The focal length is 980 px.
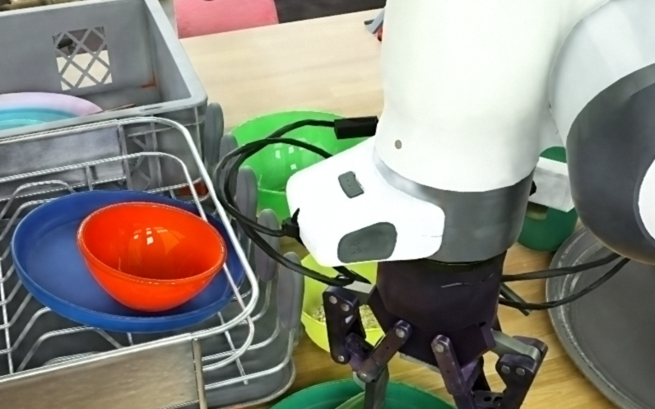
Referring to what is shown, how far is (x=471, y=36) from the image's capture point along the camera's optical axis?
44.8 cm

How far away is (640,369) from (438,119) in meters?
0.407

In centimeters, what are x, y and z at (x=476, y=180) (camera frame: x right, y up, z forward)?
(7.4, 1.2, 49.1)

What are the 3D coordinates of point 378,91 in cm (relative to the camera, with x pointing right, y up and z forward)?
(6.3, 13.7, 120.1)

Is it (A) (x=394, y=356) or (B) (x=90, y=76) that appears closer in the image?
(A) (x=394, y=356)

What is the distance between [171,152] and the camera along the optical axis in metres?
0.962

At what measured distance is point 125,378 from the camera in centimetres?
65.8

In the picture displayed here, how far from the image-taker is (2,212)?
892 mm

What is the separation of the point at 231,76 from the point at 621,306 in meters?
0.596

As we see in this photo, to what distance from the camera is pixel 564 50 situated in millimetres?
475

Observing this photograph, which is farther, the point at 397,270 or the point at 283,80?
the point at 283,80

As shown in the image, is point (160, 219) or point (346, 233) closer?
point (346, 233)

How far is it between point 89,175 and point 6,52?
299 millimetres

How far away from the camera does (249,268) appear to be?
2.354 feet

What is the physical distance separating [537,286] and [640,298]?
8.9 cm

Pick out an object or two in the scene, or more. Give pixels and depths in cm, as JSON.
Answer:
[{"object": "orange bowl", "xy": [119, 244], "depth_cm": 78.1}, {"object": "grey plastic crate", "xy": [140, 58], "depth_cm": 118.9}]

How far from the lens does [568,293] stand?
862 millimetres

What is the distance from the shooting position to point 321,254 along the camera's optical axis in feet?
1.655
